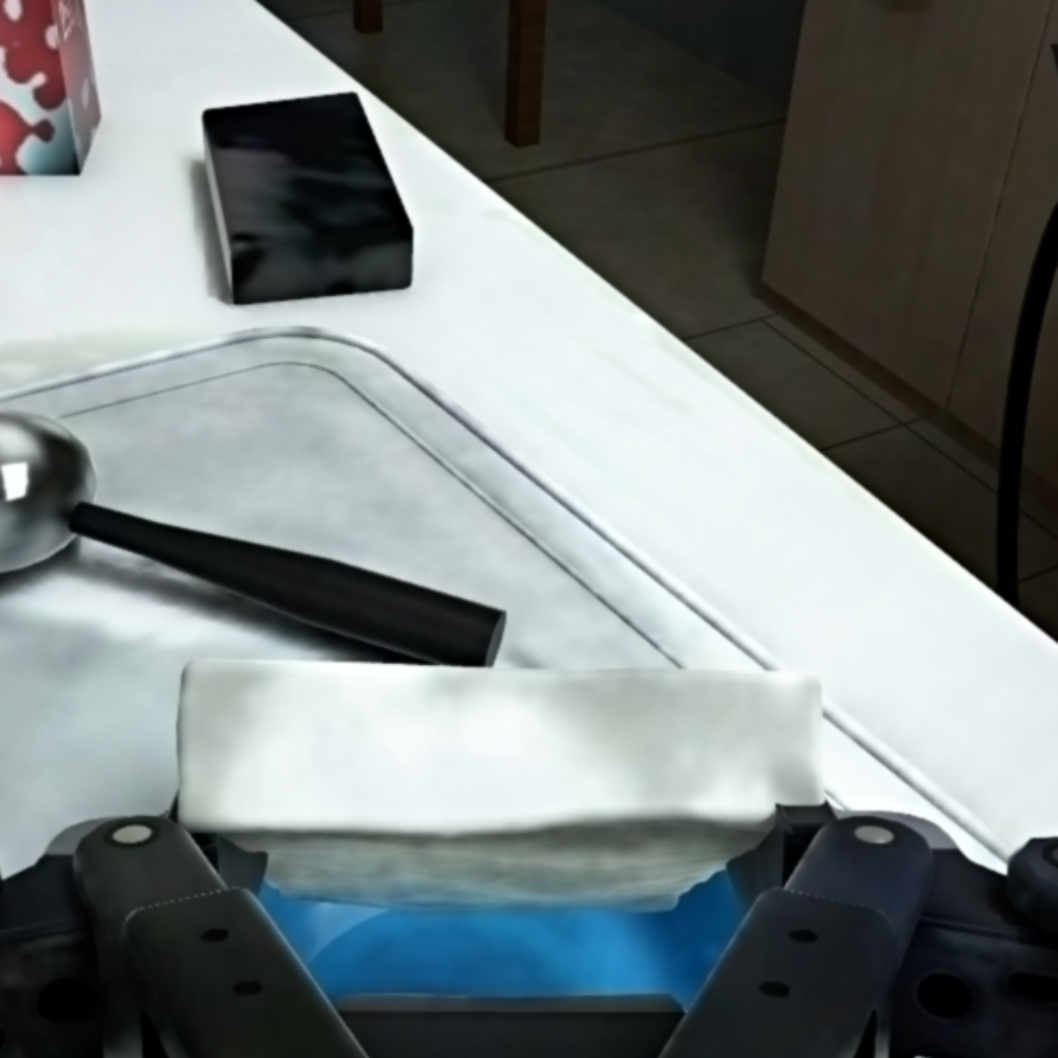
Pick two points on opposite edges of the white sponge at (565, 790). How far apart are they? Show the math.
Physical size ≈ 7.1 cm
Opposite edges: (179, 783), (824, 796)
Apparent size = √((824 − 179)² + (796 − 783)²) = 645 px
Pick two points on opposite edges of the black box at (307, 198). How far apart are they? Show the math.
Physical size ≈ 6.8 cm
Opposite edges: (215, 209), (395, 188)
Apparent size = √((395 − 215)² + (209 − 188)²) = 181 px
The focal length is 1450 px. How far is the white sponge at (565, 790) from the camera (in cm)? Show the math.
Distance from the camera = focal length × physical size / apparent size = 1450 × 7.1 / 645 = 16.0 cm
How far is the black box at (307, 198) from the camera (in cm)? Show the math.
Distance from the camera = focal length × physical size / apparent size = 1450 × 6.8 / 181 = 54.5 cm
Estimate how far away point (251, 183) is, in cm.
54.8
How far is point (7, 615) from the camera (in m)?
0.381
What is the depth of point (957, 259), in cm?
199.1
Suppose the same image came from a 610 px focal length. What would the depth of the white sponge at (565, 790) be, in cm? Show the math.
Distance from the camera = focal length × physical size / apparent size = 610 × 7.1 / 645 = 6.7 cm
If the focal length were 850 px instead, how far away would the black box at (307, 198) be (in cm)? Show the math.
Distance from the camera = focal length × physical size / apparent size = 850 × 6.8 / 181 = 31.9 cm
